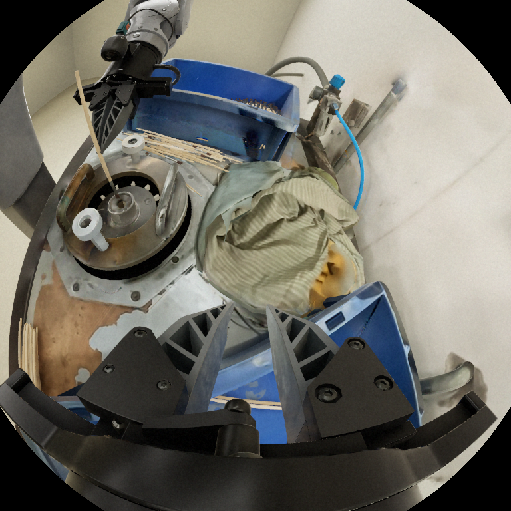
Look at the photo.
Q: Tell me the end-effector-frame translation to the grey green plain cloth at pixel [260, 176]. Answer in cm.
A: right: 1.1 centimeters, up: 11.2 centimeters, forward: 27.3 centimeters
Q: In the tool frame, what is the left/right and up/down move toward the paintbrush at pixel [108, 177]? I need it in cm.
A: left: 18.7 centimeters, up: 10.6 centimeters
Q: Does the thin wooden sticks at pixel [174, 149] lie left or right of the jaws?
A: left
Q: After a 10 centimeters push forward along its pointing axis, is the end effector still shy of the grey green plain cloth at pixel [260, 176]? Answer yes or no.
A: yes
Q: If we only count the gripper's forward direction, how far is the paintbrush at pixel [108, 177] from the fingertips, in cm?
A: 11.5 centimeters
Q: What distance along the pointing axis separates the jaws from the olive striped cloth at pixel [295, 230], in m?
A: 0.205 meters
